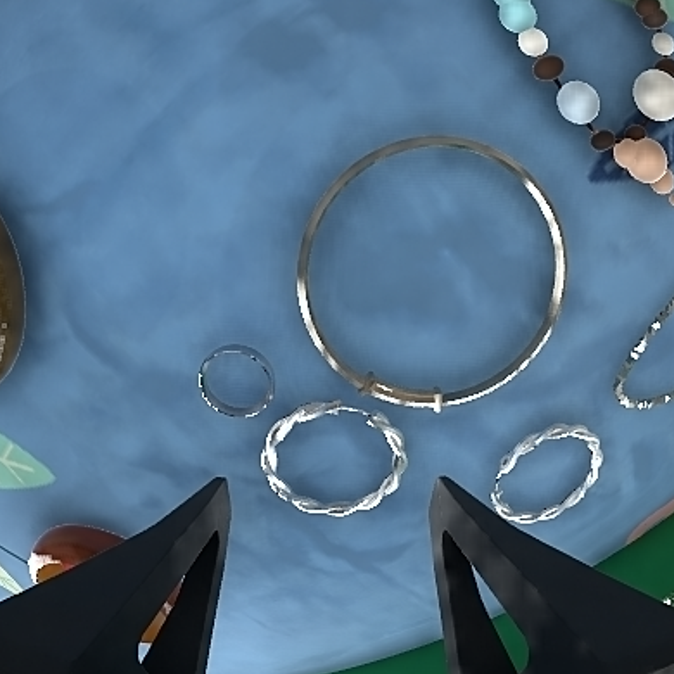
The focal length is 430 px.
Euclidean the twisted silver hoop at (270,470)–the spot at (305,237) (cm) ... 6.7
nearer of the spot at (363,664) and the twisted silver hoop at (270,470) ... twisted silver hoop at (270,470)
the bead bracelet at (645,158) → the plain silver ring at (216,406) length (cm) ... 12.9
